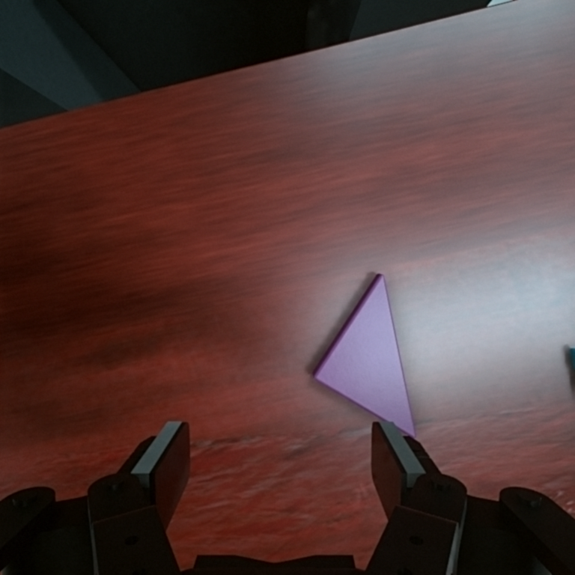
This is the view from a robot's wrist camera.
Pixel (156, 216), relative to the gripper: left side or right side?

left

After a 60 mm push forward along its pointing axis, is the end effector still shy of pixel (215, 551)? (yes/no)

yes

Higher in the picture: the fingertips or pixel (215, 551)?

the fingertips

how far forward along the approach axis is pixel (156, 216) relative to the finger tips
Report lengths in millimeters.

around 84 mm

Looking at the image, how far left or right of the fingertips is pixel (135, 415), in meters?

left by 0.084 m

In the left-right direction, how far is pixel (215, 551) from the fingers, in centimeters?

left by 4.0 cm

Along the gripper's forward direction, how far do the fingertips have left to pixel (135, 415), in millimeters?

around 86 mm

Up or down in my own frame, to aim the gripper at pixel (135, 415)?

down

